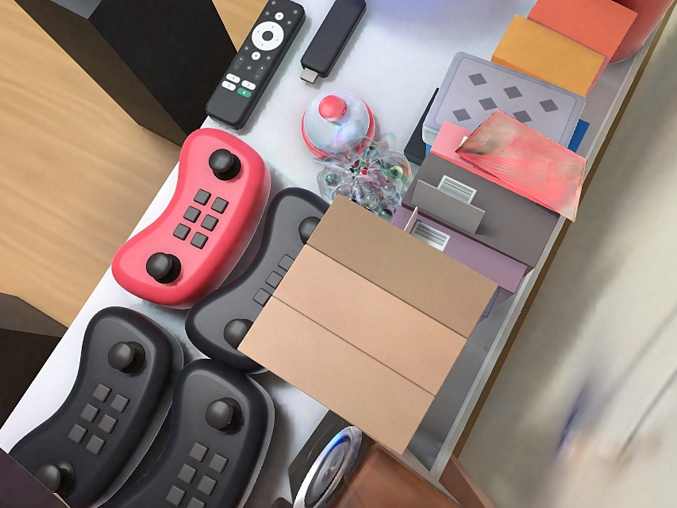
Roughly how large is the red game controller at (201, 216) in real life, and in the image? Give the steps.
Physical span ≈ 14.7 cm
Endpoints: (149, 301), (247, 143)
Apparent span = √((247 - 149)² + (301 - 143)²) = 186 px
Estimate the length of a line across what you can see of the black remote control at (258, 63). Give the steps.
Physical span ≈ 3.8 cm
Endpoints: (238, 51), (275, 73)
Apparent span = √((275 - 238)² + (73 - 51)²) = 43 px
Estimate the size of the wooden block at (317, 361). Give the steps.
Physical span ≈ 7.5 cm
Endpoints: (254, 321), (418, 426)
Apparent span = √((418 - 254)² + (426 - 321)²) = 195 px
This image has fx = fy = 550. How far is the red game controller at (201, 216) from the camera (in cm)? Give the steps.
Depth = focal length × physical span / apparent span = 550 × 14.7 / 186 = 43.5 cm
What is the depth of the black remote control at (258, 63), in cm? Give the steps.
Depth = focal length × physical span / apparent span = 550 × 3.8 / 43 = 48.6 cm
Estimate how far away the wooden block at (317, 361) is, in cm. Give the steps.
Depth = focal length × physical span / apparent span = 550 × 7.5 / 195 = 21.2 cm
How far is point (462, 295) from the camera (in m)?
0.216
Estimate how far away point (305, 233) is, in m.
0.417
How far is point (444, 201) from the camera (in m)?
0.338
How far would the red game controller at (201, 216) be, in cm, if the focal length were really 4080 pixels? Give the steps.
Depth = focal length × physical span / apparent span = 4080 × 14.7 / 186 = 322.5 cm
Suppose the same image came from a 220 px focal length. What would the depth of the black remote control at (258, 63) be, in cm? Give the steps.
Depth = focal length × physical span / apparent span = 220 × 3.8 / 43 = 19.4 cm
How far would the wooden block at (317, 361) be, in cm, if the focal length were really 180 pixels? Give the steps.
Depth = focal length × physical span / apparent span = 180 × 7.5 / 195 = 6.9 cm
